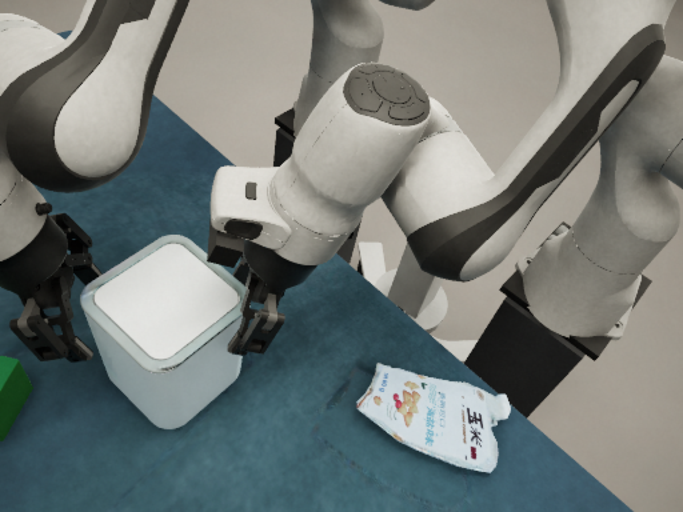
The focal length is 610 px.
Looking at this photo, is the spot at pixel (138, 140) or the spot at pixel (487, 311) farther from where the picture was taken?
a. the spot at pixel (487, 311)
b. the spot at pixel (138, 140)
a
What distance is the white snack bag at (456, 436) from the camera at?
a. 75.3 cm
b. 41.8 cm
a
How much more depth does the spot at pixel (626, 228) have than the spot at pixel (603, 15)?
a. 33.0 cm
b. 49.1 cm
a
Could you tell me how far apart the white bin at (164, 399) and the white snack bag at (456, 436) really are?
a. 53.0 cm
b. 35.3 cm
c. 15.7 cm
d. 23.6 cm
b
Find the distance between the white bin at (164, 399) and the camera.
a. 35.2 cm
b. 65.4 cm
b
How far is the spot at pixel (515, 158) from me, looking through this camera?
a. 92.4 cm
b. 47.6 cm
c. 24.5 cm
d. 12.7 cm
b
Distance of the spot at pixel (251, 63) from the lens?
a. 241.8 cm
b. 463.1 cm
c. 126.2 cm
a
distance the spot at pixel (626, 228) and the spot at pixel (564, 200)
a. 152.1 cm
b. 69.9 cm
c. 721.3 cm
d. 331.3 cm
a
